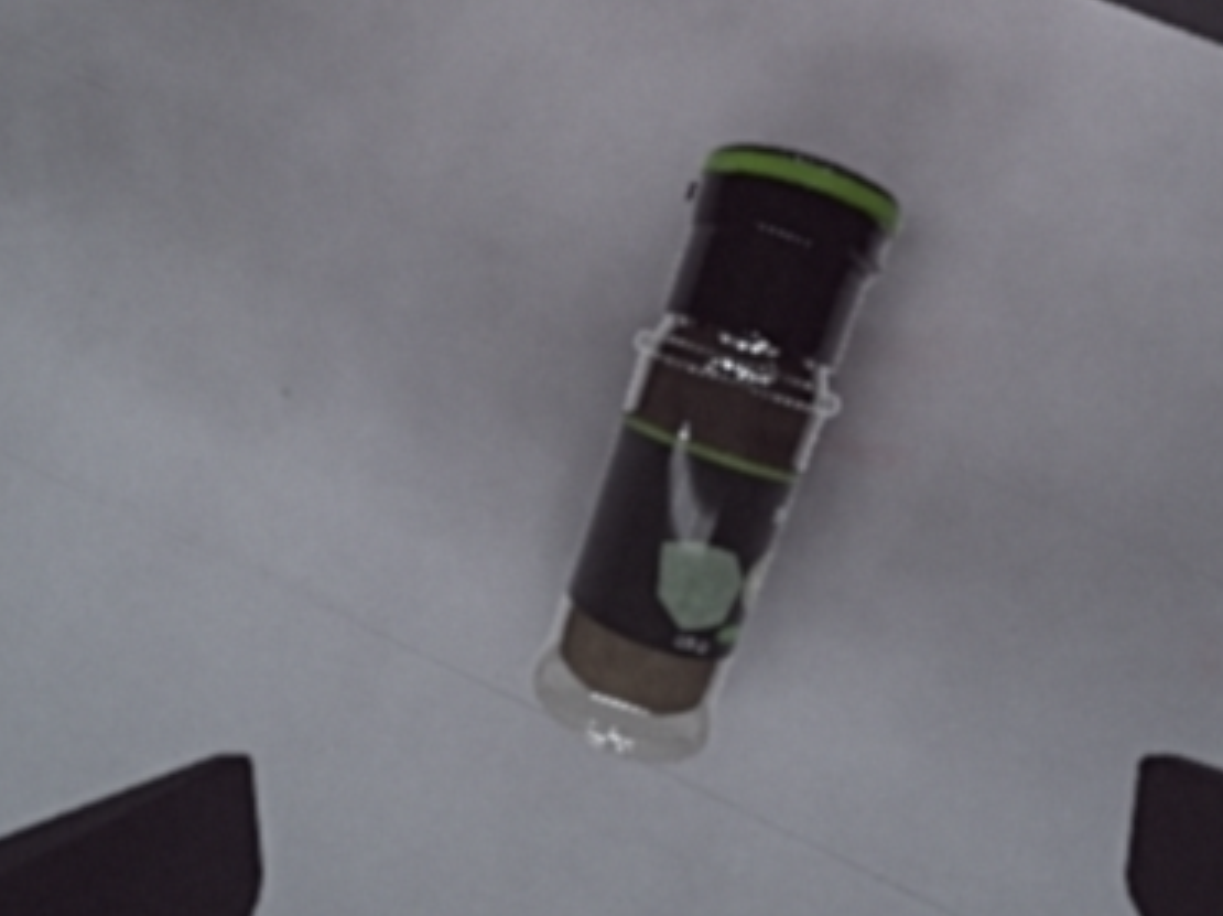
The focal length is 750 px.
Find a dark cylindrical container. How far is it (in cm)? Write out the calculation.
Pixel: (804, 223)
Opposite edges: (605, 753), (812, 156)
Span in pixels = √((812 - 605)² + (753 - 156)²) = 632 px
Actual span ≈ 11.1 cm
Distance from the camera = focal length · actual span / span in pixels = 750 · 11.1 / 632 = 13.2 cm
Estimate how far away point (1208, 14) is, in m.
0.504
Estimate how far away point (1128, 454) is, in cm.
16.5
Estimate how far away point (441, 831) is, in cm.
17.7
